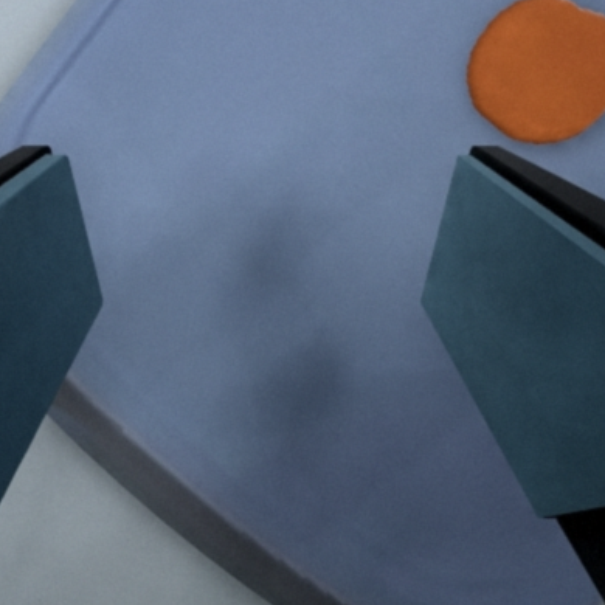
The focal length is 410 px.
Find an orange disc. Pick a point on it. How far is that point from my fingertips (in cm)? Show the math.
Where the fingertips would meet: at (261, 235), depth ≈ 7.0 cm
Orange disc: at (537, 42), depth ≈ 11.9 cm
Ahead = object depth − fingertip depth = 11.9 − 7.0 = 4.9 cm
Right of the fingertips ≈ 8.0 cm
Down from the fingertips ≈ -5.8 cm
Straight-line distance = √(ahead² + right² + down²) = √(4.9² + 8.0² + (-5.8)²) = 11.0 cm
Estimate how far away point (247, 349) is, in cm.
12.4
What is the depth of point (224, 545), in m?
0.124
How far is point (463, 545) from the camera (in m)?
0.125
